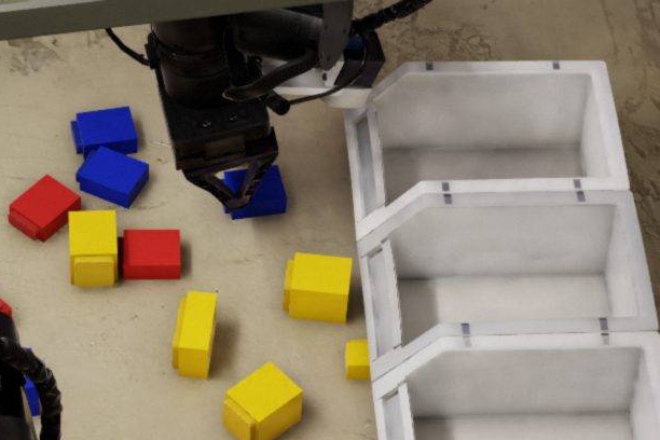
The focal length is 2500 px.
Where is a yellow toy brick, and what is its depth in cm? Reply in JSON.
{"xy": [247, 411], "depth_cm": 160.3}
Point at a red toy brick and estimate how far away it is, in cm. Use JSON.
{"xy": [41, 203], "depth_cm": 172.8}
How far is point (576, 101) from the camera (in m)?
1.760
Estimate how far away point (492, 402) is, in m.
1.630
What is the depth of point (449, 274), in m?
1.712
